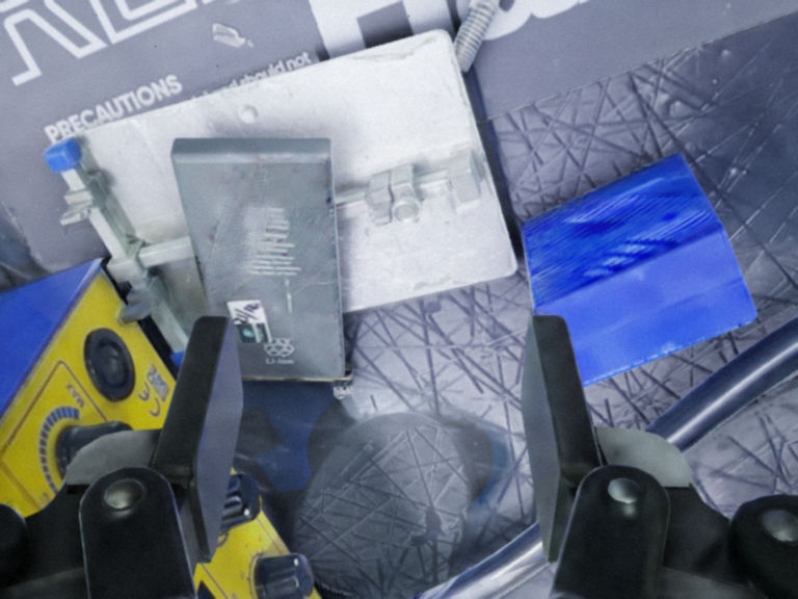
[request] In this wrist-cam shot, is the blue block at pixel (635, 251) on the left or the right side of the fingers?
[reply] right
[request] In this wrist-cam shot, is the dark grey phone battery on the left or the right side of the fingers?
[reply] left
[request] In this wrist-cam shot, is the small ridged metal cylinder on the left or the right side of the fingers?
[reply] right
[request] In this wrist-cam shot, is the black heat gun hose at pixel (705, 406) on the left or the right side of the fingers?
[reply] right
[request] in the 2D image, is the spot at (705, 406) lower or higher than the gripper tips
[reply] lower
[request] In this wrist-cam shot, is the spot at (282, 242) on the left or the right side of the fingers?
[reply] left
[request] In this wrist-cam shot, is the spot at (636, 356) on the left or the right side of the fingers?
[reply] right
